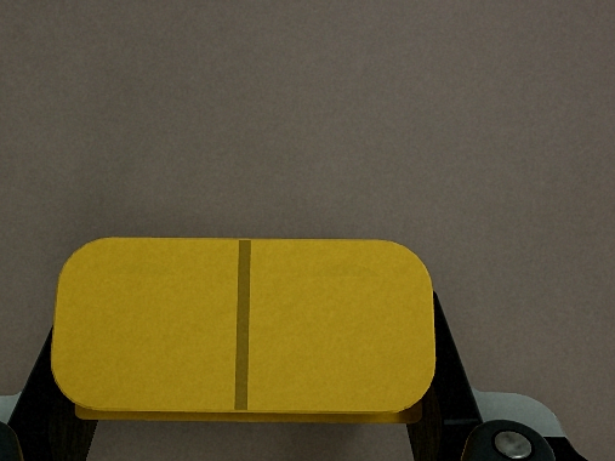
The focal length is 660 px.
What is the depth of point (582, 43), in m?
0.171
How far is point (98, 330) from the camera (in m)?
0.100
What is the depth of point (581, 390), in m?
0.162
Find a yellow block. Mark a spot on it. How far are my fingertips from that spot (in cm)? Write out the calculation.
Where the fingertips would meet: pixel (252, 310), depth ≈ 14.0 cm
Yellow block: pixel (113, 323), depth ≈ 10.0 cm
Ahead = object depth − fingertip depth = 10.0 − 14.0 = -4.0 cm
Right of the fingertips ≈ -2.0 cm
Down from the fingertips ≈ -0.1 cm
Straight-line distance = √(ahead² + right² + down²) = √((-4.0)² + (-2.0)² + (-0.1)²) = 4.5 cm
